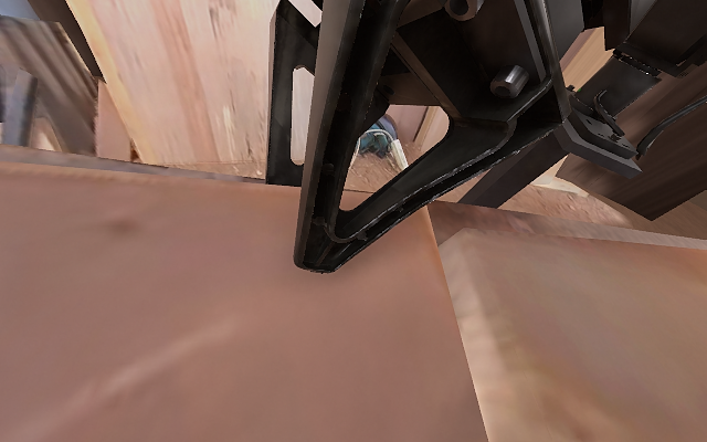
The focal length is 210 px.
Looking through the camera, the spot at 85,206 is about 6.8 cm away.
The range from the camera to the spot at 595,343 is 9.0 cm.
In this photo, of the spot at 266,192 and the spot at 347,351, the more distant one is the spot at 266,192.
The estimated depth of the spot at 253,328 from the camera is 6.1 cm.
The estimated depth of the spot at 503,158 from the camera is 5.6 cm.
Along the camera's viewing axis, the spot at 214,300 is 6.2 cm out.
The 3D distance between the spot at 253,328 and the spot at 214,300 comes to 1.4 cm.
